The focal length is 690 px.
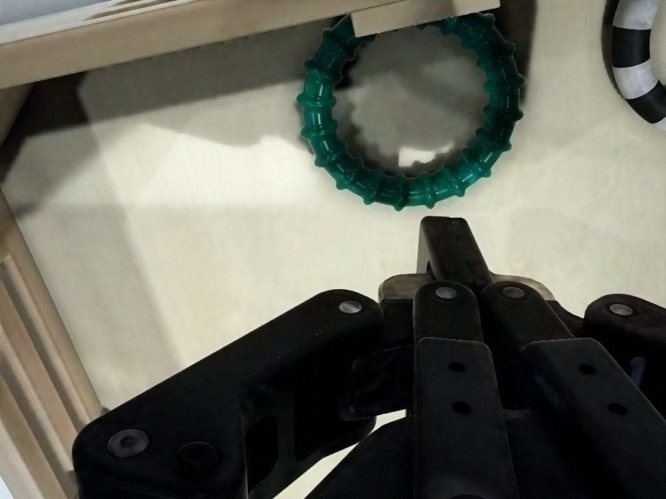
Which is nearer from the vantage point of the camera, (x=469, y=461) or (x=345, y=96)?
(x=469, y=461)

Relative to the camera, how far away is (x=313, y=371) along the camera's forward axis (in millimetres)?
134

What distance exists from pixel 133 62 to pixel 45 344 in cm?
9.6

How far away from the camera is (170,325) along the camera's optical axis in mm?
236

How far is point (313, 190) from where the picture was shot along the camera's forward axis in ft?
0.70

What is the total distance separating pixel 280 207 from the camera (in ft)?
0.71

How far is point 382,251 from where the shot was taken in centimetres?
22.4

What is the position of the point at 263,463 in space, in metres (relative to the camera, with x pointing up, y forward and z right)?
(-0.036, 0.115, -0.012)

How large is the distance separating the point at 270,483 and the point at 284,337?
24 mm

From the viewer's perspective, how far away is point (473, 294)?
13.0 cm

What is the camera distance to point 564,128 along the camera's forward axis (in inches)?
8.11

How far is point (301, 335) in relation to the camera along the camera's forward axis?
4.57 inches

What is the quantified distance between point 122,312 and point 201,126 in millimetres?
72

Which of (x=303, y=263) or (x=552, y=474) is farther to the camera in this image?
(x=303, y=263)

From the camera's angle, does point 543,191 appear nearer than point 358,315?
No

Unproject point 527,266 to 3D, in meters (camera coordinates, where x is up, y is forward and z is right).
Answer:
(-0.006, 0.227, 0.064)

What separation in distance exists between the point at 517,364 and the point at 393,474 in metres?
0.03
